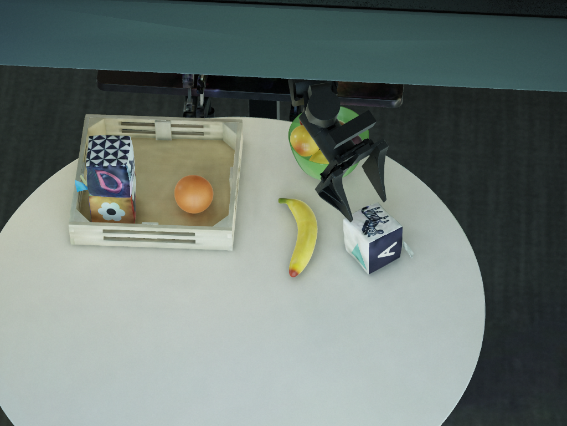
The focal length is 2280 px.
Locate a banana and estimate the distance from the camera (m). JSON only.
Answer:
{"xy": [304, 253], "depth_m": 4.142}

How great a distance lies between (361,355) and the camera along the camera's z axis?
13.211 ft

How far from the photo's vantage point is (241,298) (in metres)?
4.115

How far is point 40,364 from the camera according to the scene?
4019mm

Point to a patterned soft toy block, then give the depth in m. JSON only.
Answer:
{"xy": [101, 164], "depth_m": 4.104}

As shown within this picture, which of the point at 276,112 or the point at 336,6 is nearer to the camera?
the point at 336,6

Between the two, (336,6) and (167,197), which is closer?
(336,6)

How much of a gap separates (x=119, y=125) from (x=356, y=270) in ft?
1.828

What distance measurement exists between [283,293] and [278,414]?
27.2cm

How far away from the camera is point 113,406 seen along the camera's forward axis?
3.956 m

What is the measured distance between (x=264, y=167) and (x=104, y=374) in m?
0.566

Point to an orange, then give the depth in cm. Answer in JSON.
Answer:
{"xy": [199, 197], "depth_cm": 419.6}

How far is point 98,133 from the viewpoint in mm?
4356

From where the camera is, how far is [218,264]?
4169mm

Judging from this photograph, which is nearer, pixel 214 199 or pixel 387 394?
pixel 387 394

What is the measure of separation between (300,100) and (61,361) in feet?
2.063

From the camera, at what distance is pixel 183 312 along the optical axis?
409.5cm

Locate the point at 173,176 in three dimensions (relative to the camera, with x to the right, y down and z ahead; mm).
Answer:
(-208, -70, 4307)

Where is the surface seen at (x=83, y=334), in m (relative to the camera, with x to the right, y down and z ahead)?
(-0.356, 0.216, 4.062)

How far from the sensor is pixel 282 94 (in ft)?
14.705
